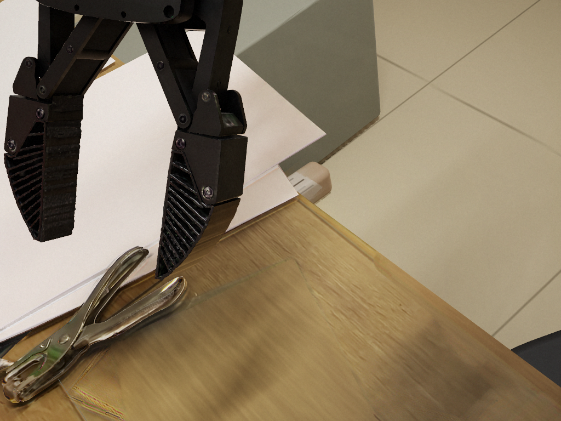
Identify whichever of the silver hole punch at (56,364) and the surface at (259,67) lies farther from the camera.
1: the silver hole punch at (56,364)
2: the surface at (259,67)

2: the surface at (259,67)

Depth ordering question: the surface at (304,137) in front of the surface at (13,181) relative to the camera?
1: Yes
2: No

2: No

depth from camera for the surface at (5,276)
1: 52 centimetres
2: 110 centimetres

1: 52 centimetres

